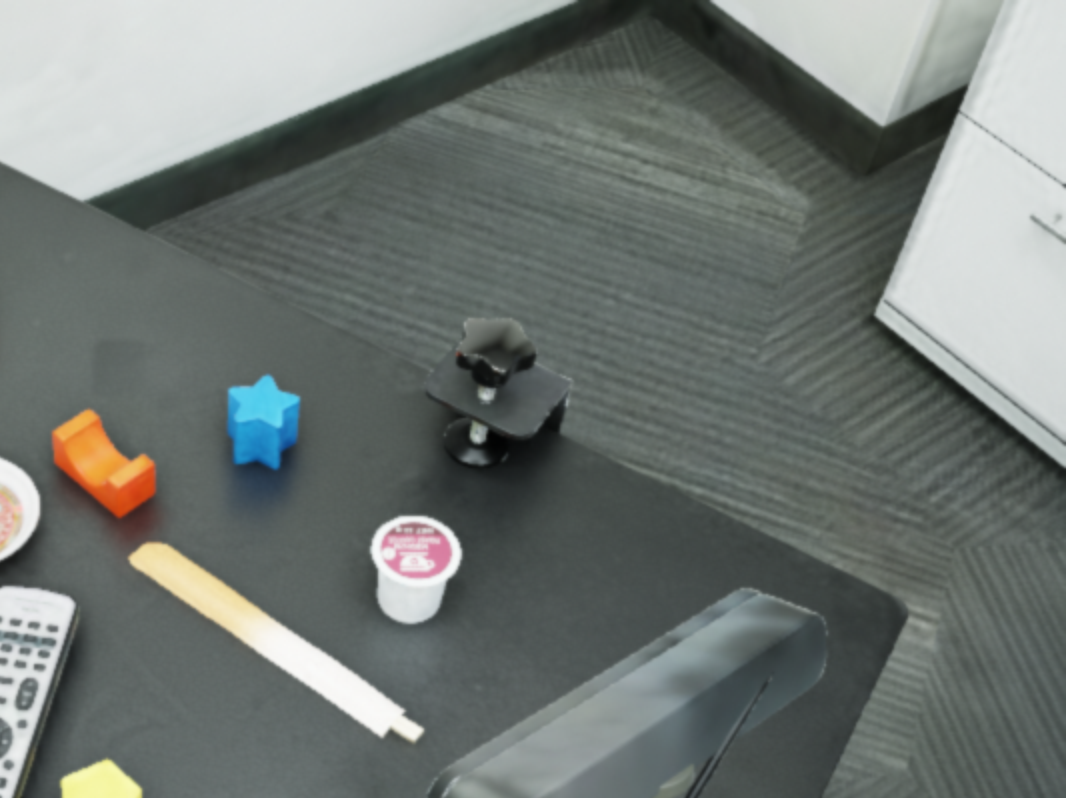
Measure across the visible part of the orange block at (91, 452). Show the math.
Actual span: about 6.8 cm
Opposite edges: (61, 426), (147, 499)
Span in pixels = sqrt((147 - 61)^2 + (499 - 426)^2) = 113 px
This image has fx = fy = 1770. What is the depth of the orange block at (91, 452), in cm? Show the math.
Distance = focal length * actual span / span in pixels = 1770 * 6.8 / 113 = 106.5 cm
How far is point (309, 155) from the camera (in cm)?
256.4
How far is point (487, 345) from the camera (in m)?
1.05
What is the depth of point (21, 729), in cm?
93.0
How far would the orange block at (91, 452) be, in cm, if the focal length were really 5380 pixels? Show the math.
Distance = focal length * actual span / span in pixels = 5380 * 6.8 / 113 = 323.8 cm
